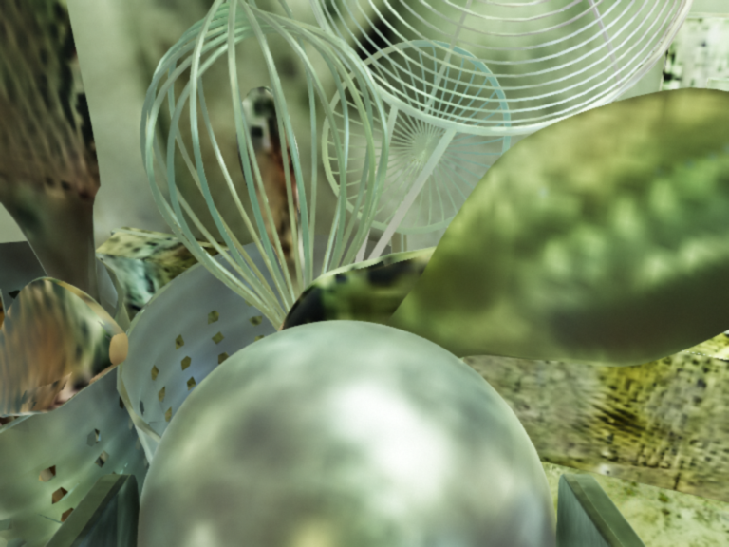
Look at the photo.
Depth of the whisk at (246, 28) from the viewer? Use a full sentence.
Answer:
The distance from the camera to the whisk at (246, 28) is 0.199m.
Depth of the wire utensil at (413, 191) from the viewer? Use a full sentence.
Answer:
The distance from the camera to the wire utensil at (413, 191) is 0.255m.
Depth of the round wire strainer at (422, 149) from the viewer? Use a full sentence.
Answer:
The distance from the camera to the round wire strainer at (422, 149) is 0.284m.
Depth of point (346, 516) from the viewer? Use a full sentence.
Answer:
The distance from the camera to point (346, 516) is 0.118m.
Depth of point (700, 537) from the viewer? Use a full sentence.
Answer:
The distance from the camera to point (700, 537) is 0.379m.
Depth of point (383, 515) from the viewer? Use a full sentence.
Answer:
The distance from the camera to point (383, 515) is 0.119m.
how far away is point (616, 253) from the camera in this shot
Use a full sentence.
Answer:
Along the camera's viewing axis, point (616, 253) is 0.160m out.
Would you say point (466, 323) or point (306, 511) is farther from the camera? Use a full sentence.
Answer:
Comparing point (466, 323) with point (306, 511), the object at greater depth is point (466, 323).
